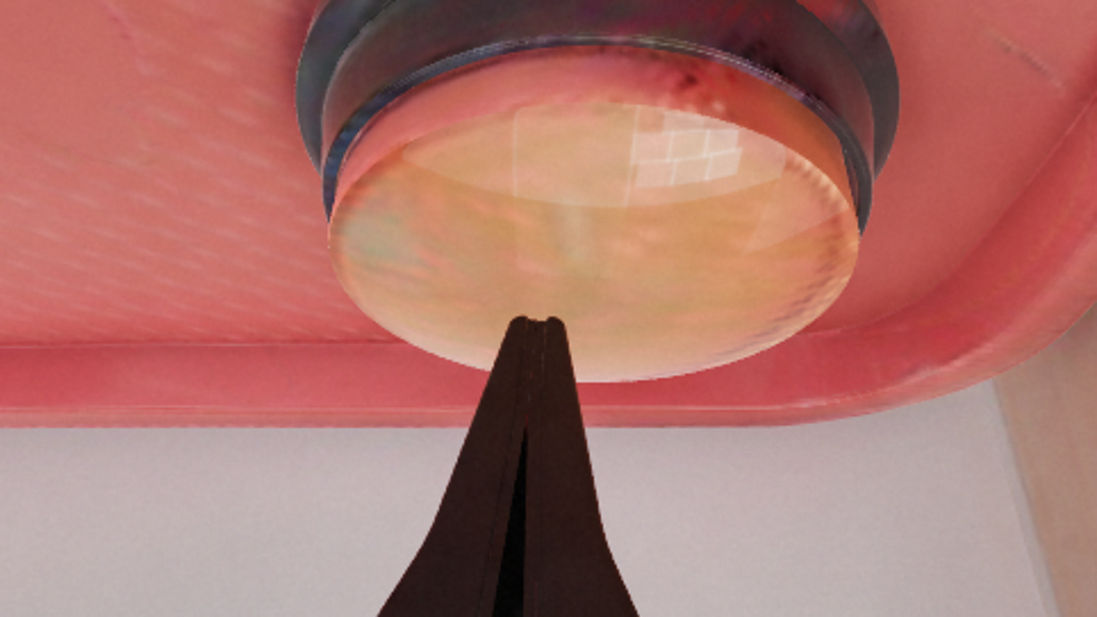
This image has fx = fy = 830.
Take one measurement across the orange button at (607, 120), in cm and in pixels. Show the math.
Real size ≈ 8.5 cm
Edges: (298, 120), (898, 120)
Size in the image = 898 - 298 = 600 px
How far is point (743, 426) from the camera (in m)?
0.200
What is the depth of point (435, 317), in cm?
11.4
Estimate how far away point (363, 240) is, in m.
0.102
